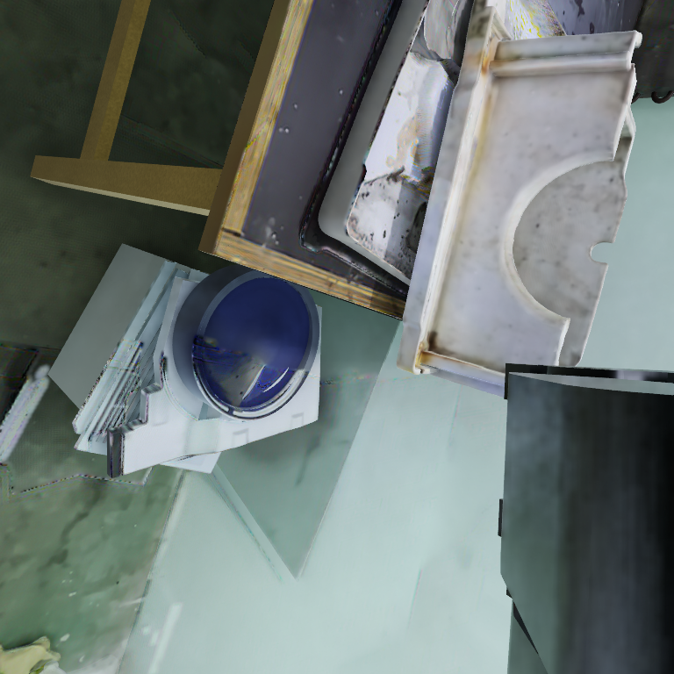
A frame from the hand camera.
In this photo, of point (130, 63) and point (433, 69), the one closer to the camera is point (433, 69).
The estimated depth of point (255, 354) from the camera is 826 millimetres.
The camera sees point (351, 160) at a depth of 416 millimetres.
